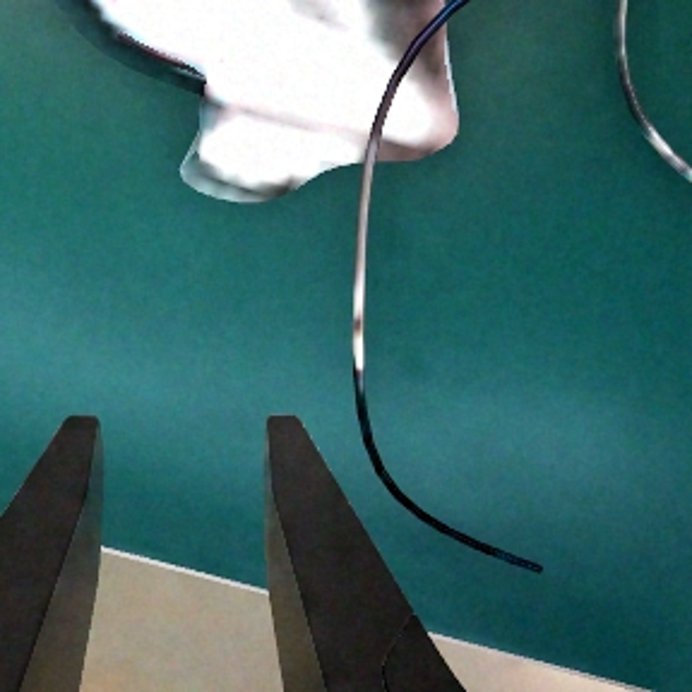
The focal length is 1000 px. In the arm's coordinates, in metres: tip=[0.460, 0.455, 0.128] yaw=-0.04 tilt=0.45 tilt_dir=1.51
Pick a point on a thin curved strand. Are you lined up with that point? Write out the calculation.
Thin curved strand: at (527, 563)
Going straight down, the gripper lands at: (189, 277)
Error right in the picture ≈ 0.078 m
Error up in the picture ≈ -0.067 m
Picture right, in the arm's axes = (cos(yaw), sin(yaw)) = (cos(-0.04), sin(-0.04)) = (0.999, -0.040)
Picture up, in the arm's axes = (-sin(yaw), cos(yaw)) = (0.040, 0.999)
Move = error right × picture right + error up × picture up = 0.078 × (0.999, -0.040) + (-0.067) × (0.040, 0.999) = (0.075, -0.070) m
Goal = tip + move = (0.460, 0.455) + (0.075, -0.070) = (0.535, 0.385) m
Distance to move = √(0.075² + (-0.070)²) = 0.103 m
Lined up (within 0.02 m)? 0.103 ≥ 0.02, so no
